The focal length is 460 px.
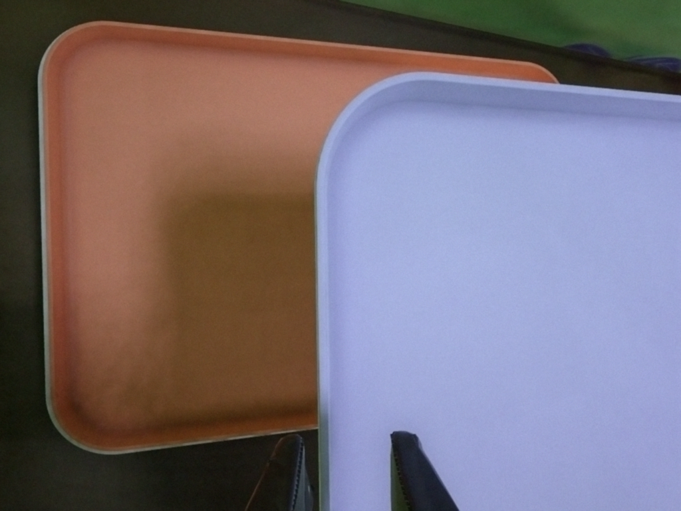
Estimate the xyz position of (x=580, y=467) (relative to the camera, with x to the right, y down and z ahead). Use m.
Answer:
(0.076, 0.067, 0.145)

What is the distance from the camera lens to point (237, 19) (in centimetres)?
29.3

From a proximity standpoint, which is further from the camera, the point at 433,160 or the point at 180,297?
the point at 180,297

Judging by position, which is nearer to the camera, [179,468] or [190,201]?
[190,201]

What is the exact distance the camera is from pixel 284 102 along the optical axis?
0.270 meters

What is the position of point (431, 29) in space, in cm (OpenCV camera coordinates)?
(6.6, -16.2, 33.2)

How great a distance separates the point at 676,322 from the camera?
15.5 cm

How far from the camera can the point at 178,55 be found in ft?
0.838

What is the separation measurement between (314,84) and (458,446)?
217 millimetres

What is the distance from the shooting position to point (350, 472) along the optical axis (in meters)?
0.126

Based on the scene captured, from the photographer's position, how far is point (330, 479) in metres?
0.118

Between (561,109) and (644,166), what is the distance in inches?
1.53

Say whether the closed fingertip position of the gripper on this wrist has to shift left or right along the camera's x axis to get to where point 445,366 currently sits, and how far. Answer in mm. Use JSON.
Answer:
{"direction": "right", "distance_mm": 29}

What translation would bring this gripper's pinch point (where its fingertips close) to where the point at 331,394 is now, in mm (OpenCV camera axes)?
(-4, -4, 27)

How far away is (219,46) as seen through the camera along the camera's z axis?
0.843 feet

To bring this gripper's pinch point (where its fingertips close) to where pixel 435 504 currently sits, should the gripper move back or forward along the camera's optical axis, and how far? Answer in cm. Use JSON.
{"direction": "back", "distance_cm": 2.4}

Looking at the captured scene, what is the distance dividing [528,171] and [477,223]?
0.078 feet

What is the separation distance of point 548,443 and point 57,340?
0.741ft

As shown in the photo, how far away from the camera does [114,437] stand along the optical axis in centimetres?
24.4

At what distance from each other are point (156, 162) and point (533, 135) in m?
0.195

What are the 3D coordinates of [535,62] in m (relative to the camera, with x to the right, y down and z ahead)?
(0.150, -0.149, 0.357)

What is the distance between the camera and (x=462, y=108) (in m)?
0.133

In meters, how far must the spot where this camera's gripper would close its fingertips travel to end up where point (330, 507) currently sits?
0.030

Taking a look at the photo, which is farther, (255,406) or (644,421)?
(255,406)

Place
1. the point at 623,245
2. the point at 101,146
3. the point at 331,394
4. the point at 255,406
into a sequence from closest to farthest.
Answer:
the point at 331,394 < the point at 623,245 < the point at 101,146 < the point at 255,406

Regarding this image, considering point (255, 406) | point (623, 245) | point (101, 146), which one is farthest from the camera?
point (255, 406)

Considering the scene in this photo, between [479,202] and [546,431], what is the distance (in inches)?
2.89
